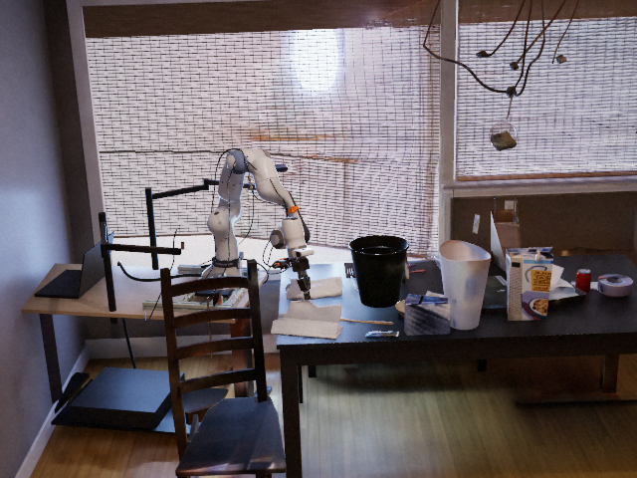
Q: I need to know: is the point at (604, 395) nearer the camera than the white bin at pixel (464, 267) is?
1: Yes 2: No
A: 2: No
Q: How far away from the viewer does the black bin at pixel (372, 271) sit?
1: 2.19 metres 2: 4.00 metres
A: 2: 4.00 metres
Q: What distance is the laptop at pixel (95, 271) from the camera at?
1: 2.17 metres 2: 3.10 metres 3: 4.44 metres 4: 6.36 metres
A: 3: 4.44 metres
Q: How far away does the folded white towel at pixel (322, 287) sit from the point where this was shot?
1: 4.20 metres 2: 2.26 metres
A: 1: 4.20 metres
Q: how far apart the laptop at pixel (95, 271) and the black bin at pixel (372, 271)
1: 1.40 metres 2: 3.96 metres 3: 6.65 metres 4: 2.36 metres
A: 1: 1.40 metres
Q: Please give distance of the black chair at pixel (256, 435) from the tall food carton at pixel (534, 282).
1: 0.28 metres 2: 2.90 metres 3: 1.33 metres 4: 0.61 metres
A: 3: 1.33 metres
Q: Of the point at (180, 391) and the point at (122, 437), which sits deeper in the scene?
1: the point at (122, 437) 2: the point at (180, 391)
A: 1: the point at (122, 437)
